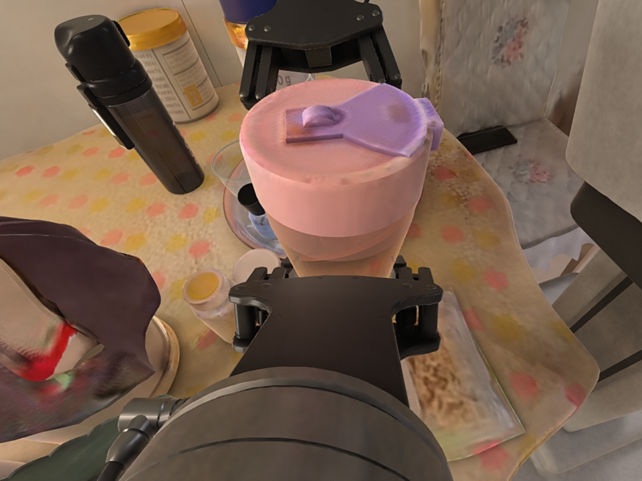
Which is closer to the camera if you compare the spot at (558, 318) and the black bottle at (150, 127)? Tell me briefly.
The spot at (558, 318), I think.

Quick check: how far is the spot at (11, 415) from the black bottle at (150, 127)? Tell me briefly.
Best guess: 376 millimetres.

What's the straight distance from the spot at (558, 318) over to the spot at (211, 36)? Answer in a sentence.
That's roughly 855 millimetres.

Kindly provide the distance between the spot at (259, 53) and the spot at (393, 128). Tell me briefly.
About 149 millimetres, straight-line.

